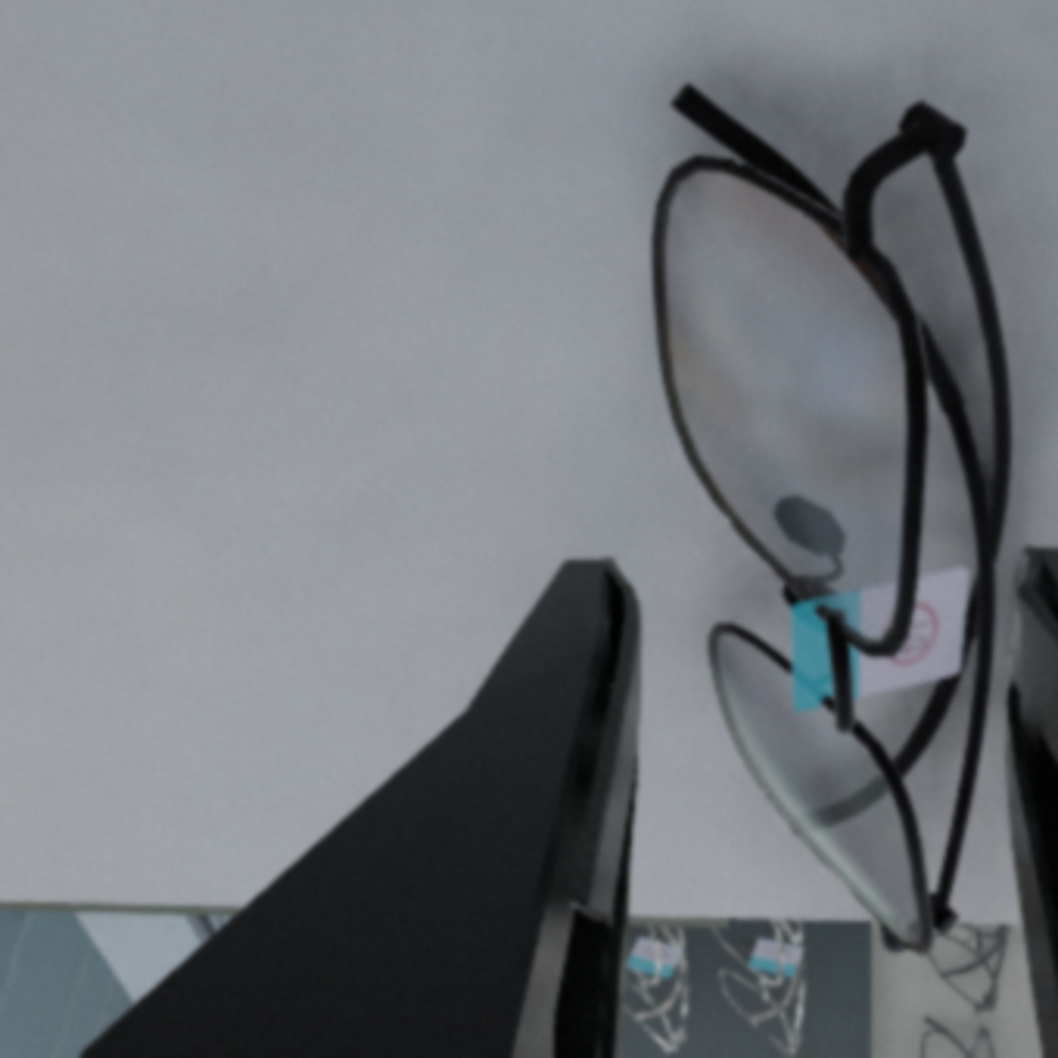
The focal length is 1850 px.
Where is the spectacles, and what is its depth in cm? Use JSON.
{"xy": [742, 250], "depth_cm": 16.4}
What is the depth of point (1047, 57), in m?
0.16
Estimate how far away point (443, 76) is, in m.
0.17
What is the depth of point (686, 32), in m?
0.16
